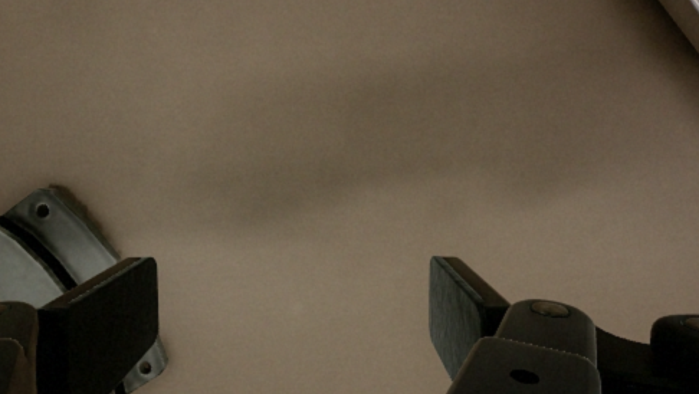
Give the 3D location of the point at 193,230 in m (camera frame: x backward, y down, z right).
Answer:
(-0.170, 0.013, -0.062)

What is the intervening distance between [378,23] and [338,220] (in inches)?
3.08

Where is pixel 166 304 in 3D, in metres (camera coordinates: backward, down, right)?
(-0.173, 0.043, -0.074)

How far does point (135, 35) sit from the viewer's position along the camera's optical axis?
6.38 inches

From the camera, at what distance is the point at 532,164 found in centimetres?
17.1

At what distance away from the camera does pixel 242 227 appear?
17.1 cm

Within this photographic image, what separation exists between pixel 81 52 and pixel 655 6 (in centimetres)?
22.1

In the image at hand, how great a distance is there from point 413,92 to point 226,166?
7.9 centimetres

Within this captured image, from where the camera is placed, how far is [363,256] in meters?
0.174

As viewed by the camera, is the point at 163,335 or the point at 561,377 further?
the point at 163,335

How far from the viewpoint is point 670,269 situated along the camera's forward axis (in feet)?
0.580

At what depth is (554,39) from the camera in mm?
165

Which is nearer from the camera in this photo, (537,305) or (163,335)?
(537,305)

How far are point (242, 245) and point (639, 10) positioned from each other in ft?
0.579

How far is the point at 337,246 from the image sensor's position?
17.4 cm

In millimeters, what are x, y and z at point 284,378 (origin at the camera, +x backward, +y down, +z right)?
(-179, 74, -27)

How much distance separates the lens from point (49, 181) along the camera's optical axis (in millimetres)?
170

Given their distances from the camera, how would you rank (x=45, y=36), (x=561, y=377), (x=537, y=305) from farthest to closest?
1. (x=45, y=36)
2. (x=537, y=305)
3. (x=561, y=377)

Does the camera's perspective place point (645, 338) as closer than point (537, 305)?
No

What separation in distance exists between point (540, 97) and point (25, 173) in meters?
0.207

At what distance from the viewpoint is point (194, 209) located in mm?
169

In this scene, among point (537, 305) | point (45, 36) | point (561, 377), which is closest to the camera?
point (561, 377)

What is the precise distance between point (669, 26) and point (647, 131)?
40mm
